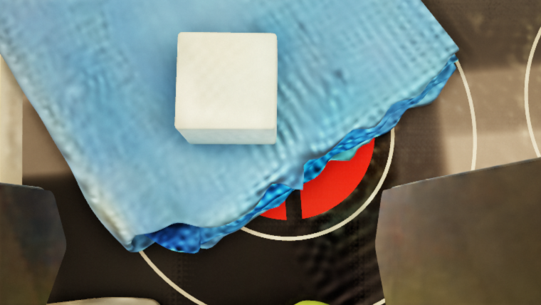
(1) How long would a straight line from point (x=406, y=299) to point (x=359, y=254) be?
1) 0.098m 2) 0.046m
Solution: 1
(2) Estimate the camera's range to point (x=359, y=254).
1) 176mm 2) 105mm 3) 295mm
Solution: 1
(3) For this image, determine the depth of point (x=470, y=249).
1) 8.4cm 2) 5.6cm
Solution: 2
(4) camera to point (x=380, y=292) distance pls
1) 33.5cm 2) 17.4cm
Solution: 2
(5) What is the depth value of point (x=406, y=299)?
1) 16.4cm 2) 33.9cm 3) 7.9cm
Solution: 3
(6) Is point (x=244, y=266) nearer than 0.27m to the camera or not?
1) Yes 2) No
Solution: 1
